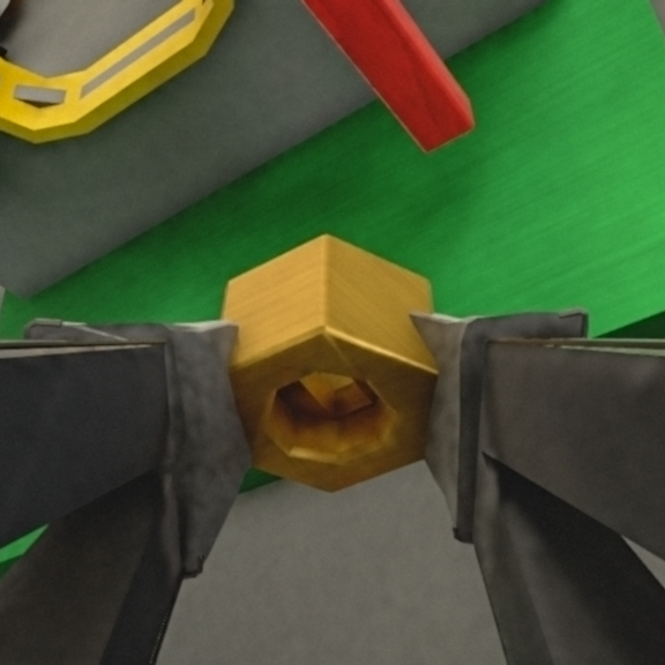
- Right or left: which way to slide the gripper toward the lever at (417, 75)?
- Right
- how far is the lever at (417, 75) in front of gripper along the direction its pointing
(in centimeters)
- 7.7 cm
